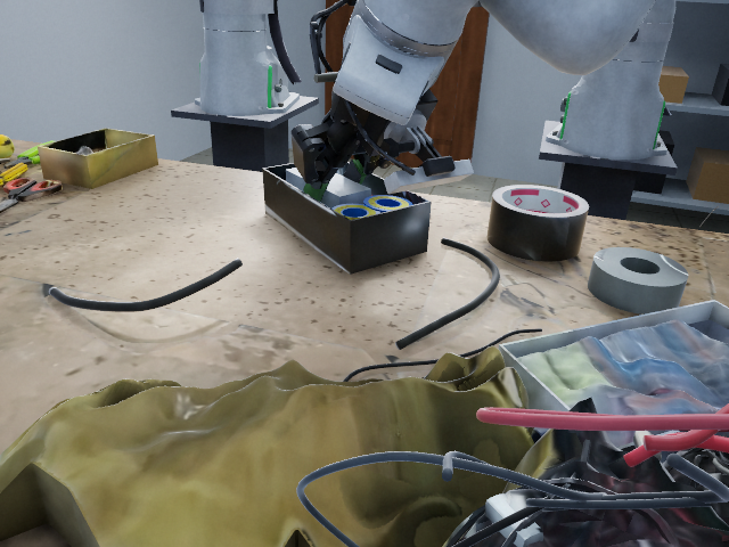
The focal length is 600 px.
Prompt: distance from camera to the open gold box at <91, 169>? I need it in cm.
Response: Around 74.0 centimetres.

Prompt: When you look at this picture and think about how far things are from the camera, which would you say is nearer, the black tray at <392, 245> or the surface at <305, 349>?
Response: The surface at <305, 349> is nearer the lens.

Prompt: Looking at this photo, what's the depth of the dark grey tape roll at <631, 267>? I need it in cm.
Response: Roughly 56.4 centimetres.

Prompt: Which one's further back, the surface at <452, 506> or the surface at <197, 186>?
Response: The farther one is the surface at <197, 186>.

Prompt: Compute the depth of the surface at <370, 522> in camera coordinates. I need it in cm.
Response: 28.3 centimetres, roughly.

Prompt: how far apart the dark grey tape roll at <631, 267> and the black tray at <392, 245>
I need it in cm.
Response: I'd say 22.5 centimetres.

